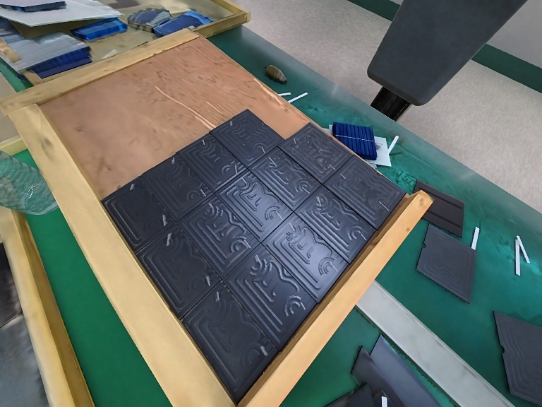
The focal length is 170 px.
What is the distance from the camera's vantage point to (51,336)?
0.167 meters

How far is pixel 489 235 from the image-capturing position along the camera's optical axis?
0.263 meters

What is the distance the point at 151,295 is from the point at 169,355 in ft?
0.165

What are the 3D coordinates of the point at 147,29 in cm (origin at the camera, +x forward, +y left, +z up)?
(39.7, 28.6, 40.1)

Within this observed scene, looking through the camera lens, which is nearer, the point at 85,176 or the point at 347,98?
the point at 85,176

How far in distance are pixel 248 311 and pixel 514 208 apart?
17.98 inches

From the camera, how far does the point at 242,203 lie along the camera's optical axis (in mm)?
198

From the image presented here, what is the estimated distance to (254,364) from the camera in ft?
0.478

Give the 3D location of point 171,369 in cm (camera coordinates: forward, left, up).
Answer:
(13.8, 8.0, -13.3)

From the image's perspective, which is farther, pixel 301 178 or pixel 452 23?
pixel 452 23

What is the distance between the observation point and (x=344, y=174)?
21.8 cm

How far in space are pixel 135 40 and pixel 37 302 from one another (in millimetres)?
514

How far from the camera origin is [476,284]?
0.231 m

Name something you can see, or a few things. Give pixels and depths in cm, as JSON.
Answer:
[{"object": "plate", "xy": [302, 249], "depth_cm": 18.2}, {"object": "wooden board", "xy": [142, 124], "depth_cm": 24.1}, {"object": "sheet", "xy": [84, 12], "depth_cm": 37.4}]

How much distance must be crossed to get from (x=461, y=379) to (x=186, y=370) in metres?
0.284

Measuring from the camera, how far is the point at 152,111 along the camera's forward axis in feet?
0.822

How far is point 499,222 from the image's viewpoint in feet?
0.899

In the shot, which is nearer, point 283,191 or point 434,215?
point 283,191
